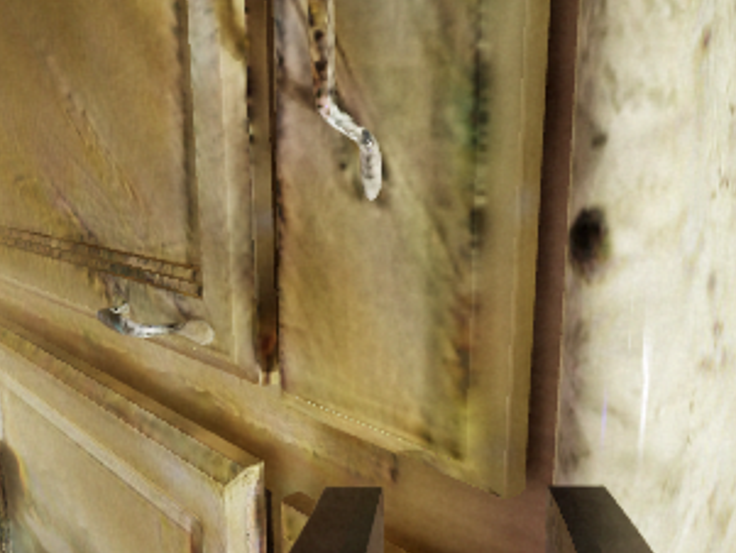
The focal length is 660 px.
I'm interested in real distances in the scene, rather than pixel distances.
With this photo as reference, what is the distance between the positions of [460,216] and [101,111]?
0.336 metres

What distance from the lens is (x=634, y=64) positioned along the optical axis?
144 mm

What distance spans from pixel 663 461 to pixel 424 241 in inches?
4.21

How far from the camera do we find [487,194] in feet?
0.686

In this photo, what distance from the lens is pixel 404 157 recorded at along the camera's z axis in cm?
23.2

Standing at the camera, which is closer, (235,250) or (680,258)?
(680,258)

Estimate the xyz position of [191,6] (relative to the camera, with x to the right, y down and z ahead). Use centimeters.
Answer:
(-8.5, -13.2, 34.4)

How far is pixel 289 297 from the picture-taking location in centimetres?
29.3

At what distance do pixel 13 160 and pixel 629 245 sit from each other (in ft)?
1.980

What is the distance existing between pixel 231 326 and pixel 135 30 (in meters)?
0.193

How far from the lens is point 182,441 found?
403mm

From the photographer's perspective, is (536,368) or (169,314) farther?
(169,314)

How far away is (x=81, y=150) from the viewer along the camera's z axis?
50.0cm

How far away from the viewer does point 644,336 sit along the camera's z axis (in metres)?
0.151

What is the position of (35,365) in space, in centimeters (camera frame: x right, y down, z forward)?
(-27.9, 7.7, 59.8)

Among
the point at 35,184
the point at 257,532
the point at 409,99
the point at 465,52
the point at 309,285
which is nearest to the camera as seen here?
the point at 465,52

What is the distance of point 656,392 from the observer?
0.154m
